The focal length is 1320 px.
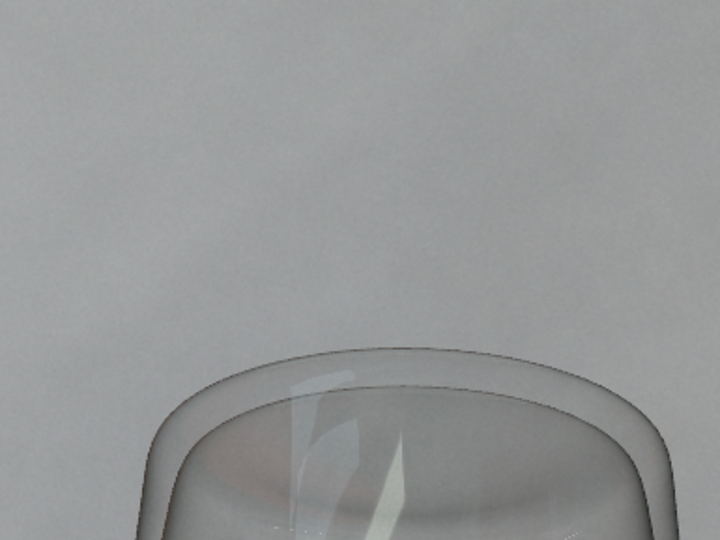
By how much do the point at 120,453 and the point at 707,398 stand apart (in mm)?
110

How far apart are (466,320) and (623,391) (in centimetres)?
3.2

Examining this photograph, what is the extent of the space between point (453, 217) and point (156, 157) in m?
0.053

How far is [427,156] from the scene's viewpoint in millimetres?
234

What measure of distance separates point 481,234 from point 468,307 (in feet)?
0.045

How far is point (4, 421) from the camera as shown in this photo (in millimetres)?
252

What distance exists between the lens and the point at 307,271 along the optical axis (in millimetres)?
240

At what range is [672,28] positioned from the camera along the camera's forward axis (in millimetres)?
225

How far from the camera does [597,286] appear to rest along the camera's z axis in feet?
0.777

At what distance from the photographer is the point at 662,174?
0.759 feet

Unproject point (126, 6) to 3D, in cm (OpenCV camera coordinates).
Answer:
(-4.0, -4.5, 23.2)

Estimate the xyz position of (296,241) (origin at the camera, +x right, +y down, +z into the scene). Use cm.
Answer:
(-1.1, -0.5, 23.9)

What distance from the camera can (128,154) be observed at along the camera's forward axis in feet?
0.781

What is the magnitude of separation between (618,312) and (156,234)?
0.084m

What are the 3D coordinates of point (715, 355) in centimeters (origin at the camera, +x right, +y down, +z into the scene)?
(6.5, 1.6, 23.8)

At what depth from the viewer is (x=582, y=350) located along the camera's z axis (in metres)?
0.240

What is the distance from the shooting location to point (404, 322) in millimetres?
241
